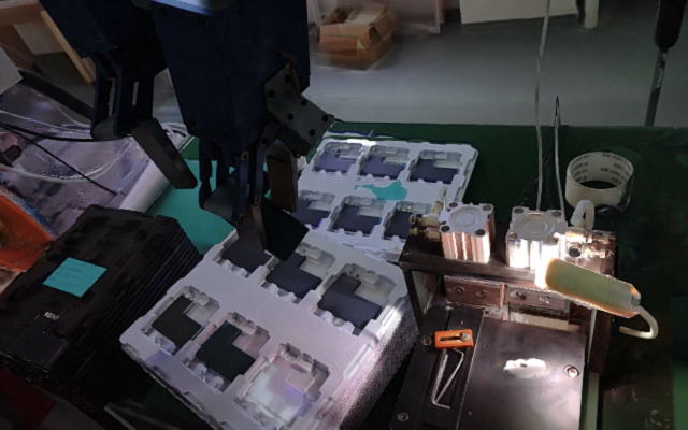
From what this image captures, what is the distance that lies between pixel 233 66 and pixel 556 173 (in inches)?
27.72

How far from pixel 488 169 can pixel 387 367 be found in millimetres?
423

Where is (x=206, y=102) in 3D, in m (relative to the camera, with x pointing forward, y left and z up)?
(0.270, 0.075, 0.061)

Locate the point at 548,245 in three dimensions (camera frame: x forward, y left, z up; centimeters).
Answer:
(44.3, -18.3, -2.7)

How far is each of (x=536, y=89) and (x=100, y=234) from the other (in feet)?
2.291

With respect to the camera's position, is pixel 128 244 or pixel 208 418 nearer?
pixel 208 418

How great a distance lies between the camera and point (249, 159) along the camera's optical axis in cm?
31.5

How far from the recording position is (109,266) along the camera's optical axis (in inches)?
29.81

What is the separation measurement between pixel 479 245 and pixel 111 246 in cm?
59.2

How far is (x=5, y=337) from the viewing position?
0.702 meters

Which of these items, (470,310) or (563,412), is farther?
(470,310)

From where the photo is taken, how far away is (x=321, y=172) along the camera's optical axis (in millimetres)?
969

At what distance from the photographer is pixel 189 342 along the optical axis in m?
0.645

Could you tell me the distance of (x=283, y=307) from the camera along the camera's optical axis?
2.120 ft

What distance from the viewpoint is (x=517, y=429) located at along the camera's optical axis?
1.531 feet

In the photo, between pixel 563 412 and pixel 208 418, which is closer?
pixel 563 412

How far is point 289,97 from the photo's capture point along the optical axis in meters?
0.303
